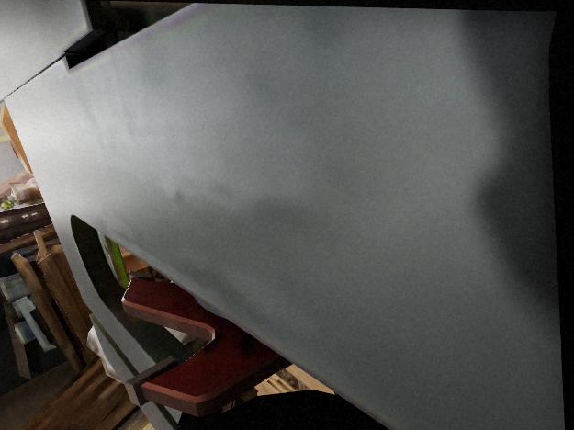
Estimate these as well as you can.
Operator: What's the distance to point (326, 283) from the camera position?
Robot: About 6.1 centimetres
Operator: Please compare point (346, 429) and point (467, 30) and say which is nearer to the camera.
Robot: Point (467, 30)
Operator: Camera-wise, point (188, 265) or point (367, 368), which is closer?
Robot: Point (367, 368)
Operator: what depth is point (339, 335) at
Robot: About 6.3 centimetres
